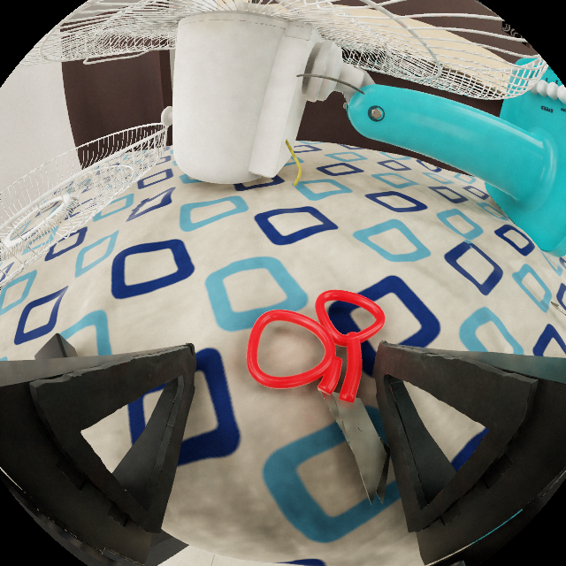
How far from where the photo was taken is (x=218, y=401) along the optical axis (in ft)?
0.253

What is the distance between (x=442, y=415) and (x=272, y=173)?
0.203 m

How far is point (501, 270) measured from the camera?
0.130 meters

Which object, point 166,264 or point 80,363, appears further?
point 166,264

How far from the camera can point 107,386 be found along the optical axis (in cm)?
3.5

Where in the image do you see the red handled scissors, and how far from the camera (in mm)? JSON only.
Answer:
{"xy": [372, 468], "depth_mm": 54}

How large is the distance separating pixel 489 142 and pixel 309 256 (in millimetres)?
201

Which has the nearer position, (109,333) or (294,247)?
(109,333)

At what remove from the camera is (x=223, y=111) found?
140 mm

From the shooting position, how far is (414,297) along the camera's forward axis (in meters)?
0.109

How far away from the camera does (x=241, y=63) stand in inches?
4.37

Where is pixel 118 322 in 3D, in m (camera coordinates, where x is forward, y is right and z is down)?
(0.100, -0.085, 0.020)

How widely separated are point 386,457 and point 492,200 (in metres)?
0.370

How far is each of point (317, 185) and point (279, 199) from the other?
1.84 inches

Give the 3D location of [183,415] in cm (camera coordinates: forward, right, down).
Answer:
(6.7, -3.4, 4.5)

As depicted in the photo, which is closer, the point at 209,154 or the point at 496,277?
the point at 496,277

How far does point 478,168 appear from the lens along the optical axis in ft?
0.496

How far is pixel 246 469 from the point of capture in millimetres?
60
